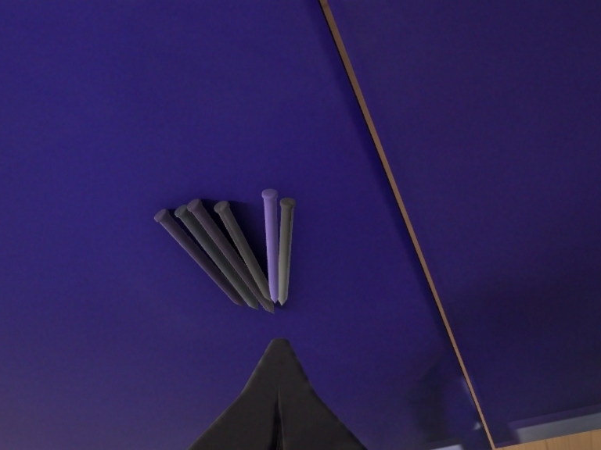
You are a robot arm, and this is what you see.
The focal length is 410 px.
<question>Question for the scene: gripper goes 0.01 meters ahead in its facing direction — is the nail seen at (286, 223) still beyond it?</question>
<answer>yes</answer>
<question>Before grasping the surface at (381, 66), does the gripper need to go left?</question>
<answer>no</answer>
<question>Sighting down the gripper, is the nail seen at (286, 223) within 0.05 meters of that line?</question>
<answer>yes</answer>
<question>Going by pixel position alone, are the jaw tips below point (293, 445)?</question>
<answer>No.</answer>
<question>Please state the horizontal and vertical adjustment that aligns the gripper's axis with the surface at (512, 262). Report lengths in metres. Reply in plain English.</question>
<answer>The horizontal and vertical correction to target the surface at (512, 262) is 0.085 meters right and 0.009 meters up.</answer>
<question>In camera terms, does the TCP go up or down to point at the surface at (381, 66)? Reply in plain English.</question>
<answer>Judging by the wrist camera, the tool tip reaches alignment with the surface at (381, 66) by moving up.</answer>
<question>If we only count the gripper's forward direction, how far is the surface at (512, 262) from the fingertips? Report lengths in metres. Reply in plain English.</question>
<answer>Depth-wise, along the approach, the surface at (512, 262) lies in front of the fingers by 0.036 meters.</answer>
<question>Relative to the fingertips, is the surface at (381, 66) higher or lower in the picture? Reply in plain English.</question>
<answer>The surface at (381, 66) is higher in the picture.</answer>
